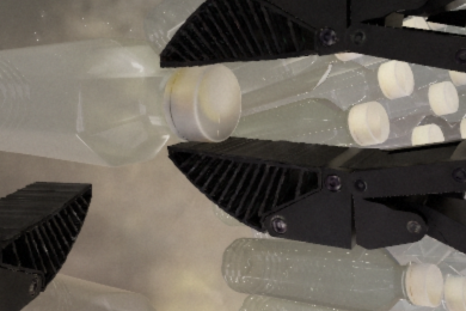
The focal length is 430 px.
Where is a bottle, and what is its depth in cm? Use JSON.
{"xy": [78, 90], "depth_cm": 16.2}
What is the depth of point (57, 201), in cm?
15.8
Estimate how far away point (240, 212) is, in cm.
14.6
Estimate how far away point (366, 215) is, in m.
0.120
